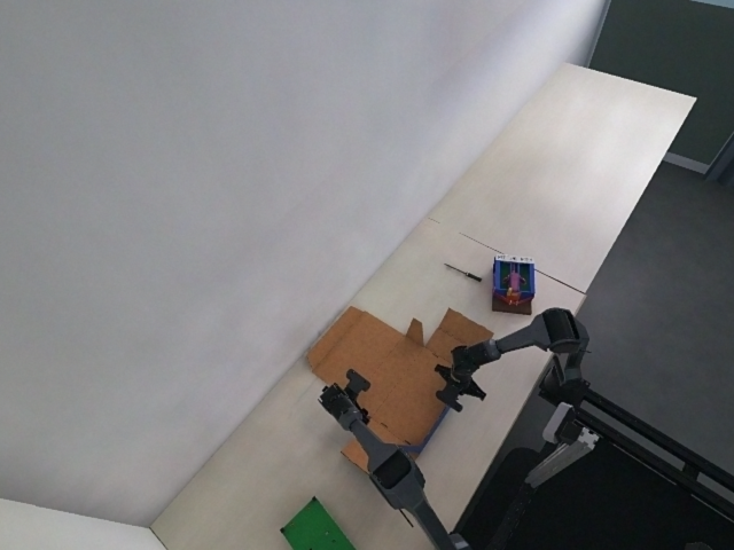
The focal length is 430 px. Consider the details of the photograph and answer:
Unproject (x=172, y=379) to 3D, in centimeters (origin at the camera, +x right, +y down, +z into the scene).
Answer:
(-45.7, 24.7, 102.5)

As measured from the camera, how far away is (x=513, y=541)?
114.9cm

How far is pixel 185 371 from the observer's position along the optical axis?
1.05m

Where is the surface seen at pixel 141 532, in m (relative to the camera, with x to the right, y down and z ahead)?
(-0.605, 0.692, 1.172)

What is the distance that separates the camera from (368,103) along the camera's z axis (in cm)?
113.7

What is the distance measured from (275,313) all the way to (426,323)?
558 mm

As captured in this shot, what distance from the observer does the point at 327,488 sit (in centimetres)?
125.2

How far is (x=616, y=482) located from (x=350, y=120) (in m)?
1.24

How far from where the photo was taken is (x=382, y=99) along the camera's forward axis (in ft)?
3.86

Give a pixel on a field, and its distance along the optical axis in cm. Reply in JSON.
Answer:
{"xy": [302, 534], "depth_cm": 113.3}

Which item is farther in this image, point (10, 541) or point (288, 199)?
point (288, 199)

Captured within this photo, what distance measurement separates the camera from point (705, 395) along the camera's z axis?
2021 millimetres

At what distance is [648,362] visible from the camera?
2.14 m

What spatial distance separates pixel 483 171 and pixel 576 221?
0.47 m

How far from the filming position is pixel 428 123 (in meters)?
1.46

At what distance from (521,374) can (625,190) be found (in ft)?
3.30

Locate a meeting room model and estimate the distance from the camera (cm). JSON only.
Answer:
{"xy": [501, 300], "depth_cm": 154.6}

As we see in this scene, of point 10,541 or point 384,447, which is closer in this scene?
point 10,541

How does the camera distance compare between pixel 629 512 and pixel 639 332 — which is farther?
pixel 639 332
